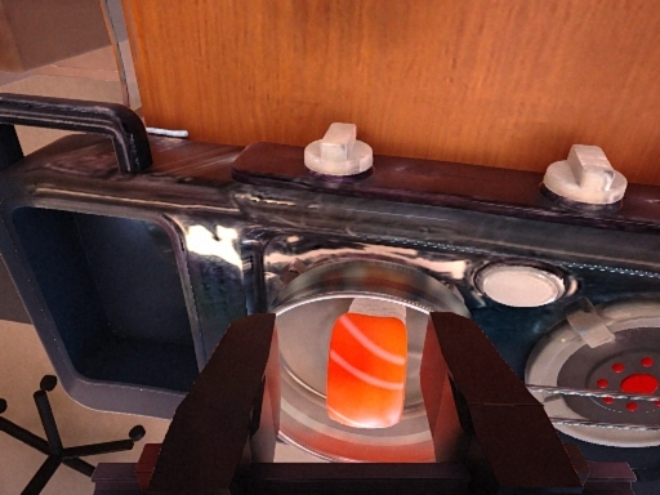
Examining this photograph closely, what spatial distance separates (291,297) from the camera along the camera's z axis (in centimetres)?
15.9

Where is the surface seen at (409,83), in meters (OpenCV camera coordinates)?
(0.031, -0.064, 0.176)

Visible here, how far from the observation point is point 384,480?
82mm

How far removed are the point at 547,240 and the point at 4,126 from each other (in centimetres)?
21.2

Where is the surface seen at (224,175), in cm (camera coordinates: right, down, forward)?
(-4.1, -2.8, 17.6)

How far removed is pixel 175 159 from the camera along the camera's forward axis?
187 millimetres

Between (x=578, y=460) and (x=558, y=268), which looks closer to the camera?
(x=578, y=460)

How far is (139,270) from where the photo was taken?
0.24m

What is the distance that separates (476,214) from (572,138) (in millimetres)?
56

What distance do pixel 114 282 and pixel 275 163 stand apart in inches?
5.17

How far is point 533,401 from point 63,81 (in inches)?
45.80

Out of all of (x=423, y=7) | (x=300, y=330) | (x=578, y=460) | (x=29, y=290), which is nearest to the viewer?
(x=578, y=460)

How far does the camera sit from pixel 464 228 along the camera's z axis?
0.16 metres

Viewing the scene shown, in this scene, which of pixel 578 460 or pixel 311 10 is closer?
pixel 578 460

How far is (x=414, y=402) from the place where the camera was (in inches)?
7.95

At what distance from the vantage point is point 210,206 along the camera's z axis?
0.17 meters

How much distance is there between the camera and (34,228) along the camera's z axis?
20.3 centimetres
